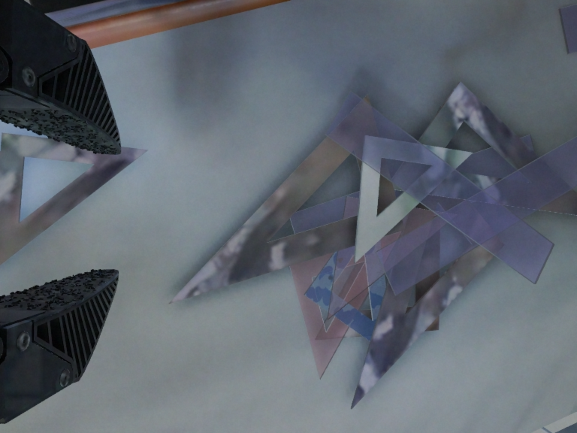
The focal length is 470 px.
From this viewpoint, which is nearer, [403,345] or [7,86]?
[7,86]

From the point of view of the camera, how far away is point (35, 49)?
12.8 cm

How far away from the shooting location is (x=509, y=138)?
0.936 feet

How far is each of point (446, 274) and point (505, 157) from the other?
0.079 meters

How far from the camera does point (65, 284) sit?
0.172 meters

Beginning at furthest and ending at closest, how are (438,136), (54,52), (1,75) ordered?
1. (438,136)
2. (54,52)
3. (1,75)

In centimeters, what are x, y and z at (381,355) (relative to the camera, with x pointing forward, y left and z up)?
(27.3, -5.4, -8.0)

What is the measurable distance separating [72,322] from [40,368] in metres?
0.019

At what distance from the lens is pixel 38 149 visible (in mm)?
236

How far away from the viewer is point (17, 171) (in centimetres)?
23.5

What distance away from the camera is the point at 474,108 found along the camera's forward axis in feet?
0.913

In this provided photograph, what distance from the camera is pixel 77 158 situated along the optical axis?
9.45 inches

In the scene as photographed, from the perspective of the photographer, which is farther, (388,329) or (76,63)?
(388,329)

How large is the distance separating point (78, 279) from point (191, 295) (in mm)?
77

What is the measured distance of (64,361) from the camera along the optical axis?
144mm

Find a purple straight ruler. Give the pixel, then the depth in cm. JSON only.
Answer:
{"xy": [422, 181], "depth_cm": 26.4}

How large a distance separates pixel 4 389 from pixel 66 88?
8.5cm

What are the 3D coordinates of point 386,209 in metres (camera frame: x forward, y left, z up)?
(0.259, -0.054, 0.004)
